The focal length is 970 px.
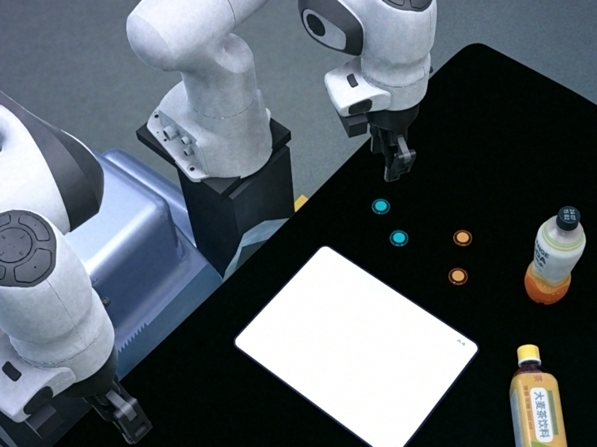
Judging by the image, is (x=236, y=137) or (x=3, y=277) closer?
(x=3, y=277)

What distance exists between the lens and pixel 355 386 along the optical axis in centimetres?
140.6

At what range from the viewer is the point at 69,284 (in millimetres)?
809

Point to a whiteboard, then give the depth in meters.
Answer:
(392, 393), 1.397 meters

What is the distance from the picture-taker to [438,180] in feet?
5.259

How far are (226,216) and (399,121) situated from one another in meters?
0.483

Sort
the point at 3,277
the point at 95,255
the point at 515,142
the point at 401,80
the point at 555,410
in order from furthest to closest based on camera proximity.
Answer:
the point at 515,142 > the point at 95,255 > the point at 555,410 > the point at 401,80 > the point at 3,277

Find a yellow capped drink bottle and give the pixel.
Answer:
[531, 386]

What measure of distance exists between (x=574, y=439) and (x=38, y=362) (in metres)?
0.802

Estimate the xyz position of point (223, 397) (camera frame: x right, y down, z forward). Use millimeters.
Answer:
(-108, 253, 1410)

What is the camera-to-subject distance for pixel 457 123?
1666mm

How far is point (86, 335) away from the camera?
0.869m

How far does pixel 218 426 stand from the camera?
138.6 cm

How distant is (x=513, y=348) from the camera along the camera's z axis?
143.3 cm

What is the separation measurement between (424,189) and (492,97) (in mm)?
232

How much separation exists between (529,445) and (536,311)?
0.244 m

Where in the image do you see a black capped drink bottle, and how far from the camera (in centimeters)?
[558, 255], 133.6 centimeters

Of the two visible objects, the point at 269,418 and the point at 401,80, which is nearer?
the point at 401,80

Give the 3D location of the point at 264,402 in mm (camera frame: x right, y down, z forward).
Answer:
(-49, 258, 1403)

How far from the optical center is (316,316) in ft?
4.828
